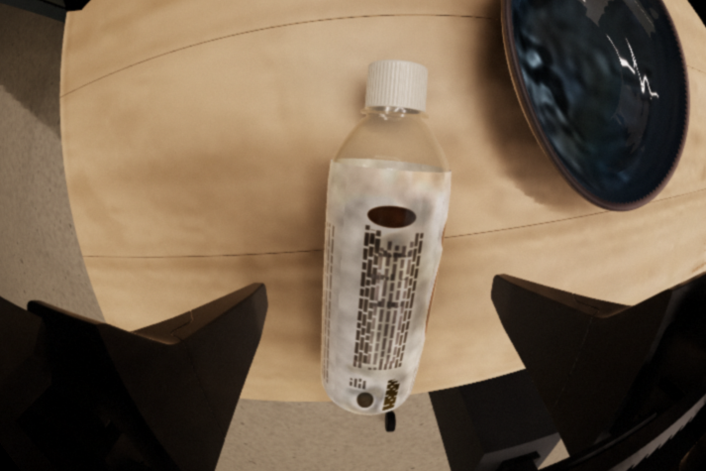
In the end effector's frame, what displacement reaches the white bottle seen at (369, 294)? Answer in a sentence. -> Move 0.003 m to the left, 0.015 m down and 0.028 m forward.
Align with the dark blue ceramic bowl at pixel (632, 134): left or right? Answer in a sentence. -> To bring the tool in line with the dark blue ceramic bowl, nudge it right.
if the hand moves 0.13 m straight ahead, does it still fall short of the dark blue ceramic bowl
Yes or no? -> No
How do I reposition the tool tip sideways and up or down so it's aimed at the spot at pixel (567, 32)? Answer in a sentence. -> The gripper is lined up with the spot at pixel (567, 32) once it moves 0.151 m to the right and 0.146 m up.
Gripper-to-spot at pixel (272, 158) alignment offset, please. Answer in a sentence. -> To face the spot at pixel (272, 158) head-on, the hand should translate 0.062 m to the left and 0.045 m up.
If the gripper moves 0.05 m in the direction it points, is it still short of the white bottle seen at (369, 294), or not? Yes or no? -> No
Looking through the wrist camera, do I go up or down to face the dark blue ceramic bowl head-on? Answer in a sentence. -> In the gripper's camera frame, the direction toward the dark blue ceramic bowl is up.
